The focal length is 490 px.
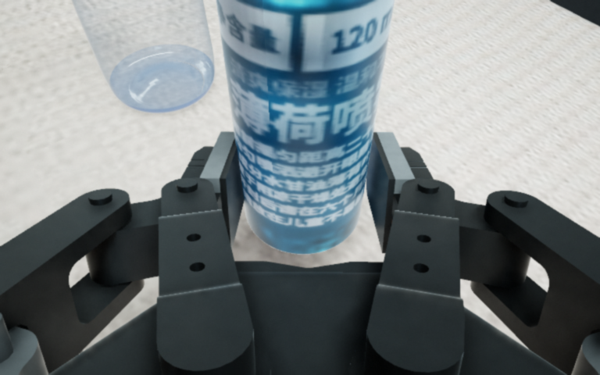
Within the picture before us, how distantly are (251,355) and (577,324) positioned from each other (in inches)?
2.45

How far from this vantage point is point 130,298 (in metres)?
0.115

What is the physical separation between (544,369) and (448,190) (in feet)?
0.171

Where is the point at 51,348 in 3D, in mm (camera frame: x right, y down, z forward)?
(-47, 31, 93)

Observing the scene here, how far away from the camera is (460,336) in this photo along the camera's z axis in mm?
61

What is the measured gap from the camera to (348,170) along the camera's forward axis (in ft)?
0.440

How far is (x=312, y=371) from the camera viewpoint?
0.221 feet

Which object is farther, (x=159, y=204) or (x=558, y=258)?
(x=159, y=204)

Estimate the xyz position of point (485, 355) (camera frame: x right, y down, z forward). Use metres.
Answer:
(0.026, 0.024, 0.070)

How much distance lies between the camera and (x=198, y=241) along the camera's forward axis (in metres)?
0.085

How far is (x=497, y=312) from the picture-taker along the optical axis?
110 millimetres

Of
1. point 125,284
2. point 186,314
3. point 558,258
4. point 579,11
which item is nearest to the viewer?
point 186,314

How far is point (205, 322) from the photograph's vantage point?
0.064m

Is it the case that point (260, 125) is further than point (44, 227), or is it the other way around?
point (260, 125)

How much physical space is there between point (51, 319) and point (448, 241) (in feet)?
0.243

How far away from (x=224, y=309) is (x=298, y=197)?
7.3 centimetres

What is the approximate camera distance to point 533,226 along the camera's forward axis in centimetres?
9.9
